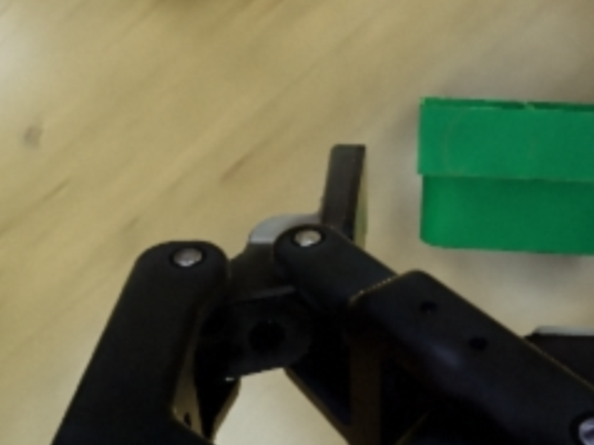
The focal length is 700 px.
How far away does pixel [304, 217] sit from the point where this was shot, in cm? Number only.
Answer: 13.2
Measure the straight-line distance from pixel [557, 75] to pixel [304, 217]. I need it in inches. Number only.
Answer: 4.6
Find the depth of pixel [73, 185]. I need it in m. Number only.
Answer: 0.238
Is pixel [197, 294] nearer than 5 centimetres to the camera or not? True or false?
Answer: false
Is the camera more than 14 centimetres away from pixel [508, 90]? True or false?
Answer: true
